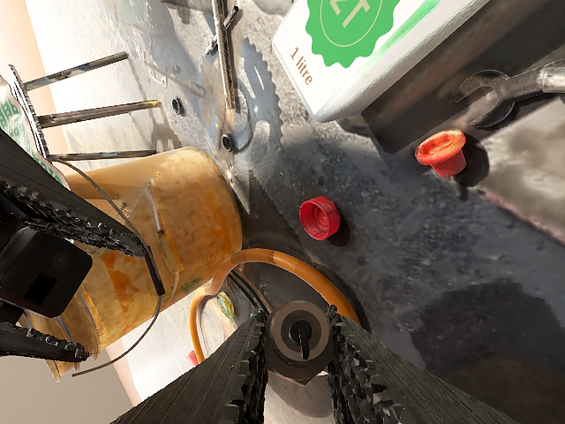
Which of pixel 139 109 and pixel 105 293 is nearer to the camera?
pixel 105 293

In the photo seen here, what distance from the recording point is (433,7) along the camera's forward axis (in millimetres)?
174

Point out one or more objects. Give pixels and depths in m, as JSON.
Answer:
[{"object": "small red plastic cap", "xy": [447, 156], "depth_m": 0.221}, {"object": "red bottle cap", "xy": [312, 215], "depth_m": 0.379}, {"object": "open end spanner", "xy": [514, 94], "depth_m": 0.201}, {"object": "long steel bar", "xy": [224, 50], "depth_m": 0.391}, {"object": "orange hose", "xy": [264, 253], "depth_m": 0.398}]

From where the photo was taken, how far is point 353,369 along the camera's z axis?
6.5 centimetres

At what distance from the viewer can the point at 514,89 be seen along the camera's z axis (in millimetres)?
201

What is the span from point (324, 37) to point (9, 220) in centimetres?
20.3

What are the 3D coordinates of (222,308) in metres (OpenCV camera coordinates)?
(-0.115, 0.186, 0.675)

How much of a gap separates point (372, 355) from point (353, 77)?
19.2 centimetres

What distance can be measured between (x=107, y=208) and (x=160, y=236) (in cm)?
6.7

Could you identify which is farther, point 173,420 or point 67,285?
point 67,285

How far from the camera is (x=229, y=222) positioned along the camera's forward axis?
49.7cm

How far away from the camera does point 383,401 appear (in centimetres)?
4.9

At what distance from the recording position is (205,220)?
1.539 feet

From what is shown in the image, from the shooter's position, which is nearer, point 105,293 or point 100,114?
point 105,293

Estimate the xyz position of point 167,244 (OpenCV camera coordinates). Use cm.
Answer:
(-14.3, 4.0, 43.4)

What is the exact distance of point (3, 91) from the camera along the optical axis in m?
0.351

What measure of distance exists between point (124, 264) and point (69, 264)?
0.200 meters

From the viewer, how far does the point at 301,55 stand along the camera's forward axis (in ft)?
0.802
